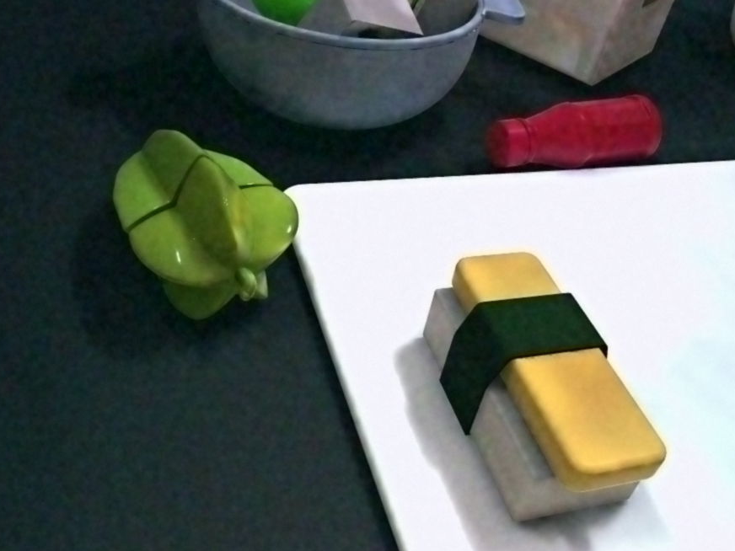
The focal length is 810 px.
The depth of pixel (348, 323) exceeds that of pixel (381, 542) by 0.049 m.
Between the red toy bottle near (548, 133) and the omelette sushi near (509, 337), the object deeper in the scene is the red toy bottle.
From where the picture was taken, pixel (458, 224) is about 0.306 m away.
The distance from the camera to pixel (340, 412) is 0.238 m.
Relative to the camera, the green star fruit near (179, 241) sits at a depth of 0.237 m.
